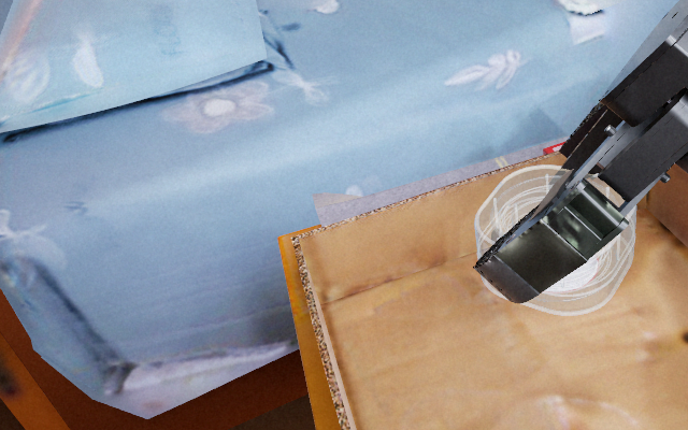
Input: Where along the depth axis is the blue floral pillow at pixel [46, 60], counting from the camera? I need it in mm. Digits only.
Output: 1137
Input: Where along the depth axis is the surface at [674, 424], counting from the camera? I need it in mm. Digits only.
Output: 386
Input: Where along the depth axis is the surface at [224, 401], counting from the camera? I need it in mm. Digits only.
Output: 1152
